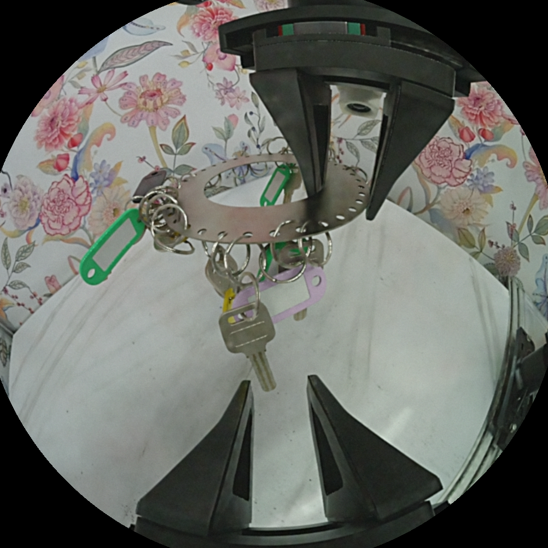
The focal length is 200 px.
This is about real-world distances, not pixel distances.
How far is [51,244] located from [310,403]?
59.3 centimetres

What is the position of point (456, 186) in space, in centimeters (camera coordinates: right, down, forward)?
(45.1, -21.7, 31.4)

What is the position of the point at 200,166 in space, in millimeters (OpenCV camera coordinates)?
(-187, -275, 437)

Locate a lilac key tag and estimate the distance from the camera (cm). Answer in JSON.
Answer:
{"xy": [273, 309], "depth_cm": 9.2}

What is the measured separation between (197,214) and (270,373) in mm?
89

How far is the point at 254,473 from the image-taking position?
12.5 cm

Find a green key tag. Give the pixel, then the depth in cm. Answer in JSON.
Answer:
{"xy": [280, 179], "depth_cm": 16.9}

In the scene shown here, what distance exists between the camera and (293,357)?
209mm

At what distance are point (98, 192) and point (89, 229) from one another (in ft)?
0.31

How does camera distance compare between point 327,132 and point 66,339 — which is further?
point 66,339

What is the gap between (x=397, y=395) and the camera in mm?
166

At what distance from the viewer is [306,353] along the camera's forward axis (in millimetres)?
212

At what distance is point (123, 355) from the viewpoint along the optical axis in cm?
20.6

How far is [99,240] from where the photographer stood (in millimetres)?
69

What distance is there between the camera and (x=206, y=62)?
0.831 ft

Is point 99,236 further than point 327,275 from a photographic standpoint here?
Yes

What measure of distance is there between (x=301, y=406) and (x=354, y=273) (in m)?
0.20

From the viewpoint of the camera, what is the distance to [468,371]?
0.16 metres

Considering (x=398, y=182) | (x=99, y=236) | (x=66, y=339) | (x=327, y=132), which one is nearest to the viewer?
(x=327, y=132)
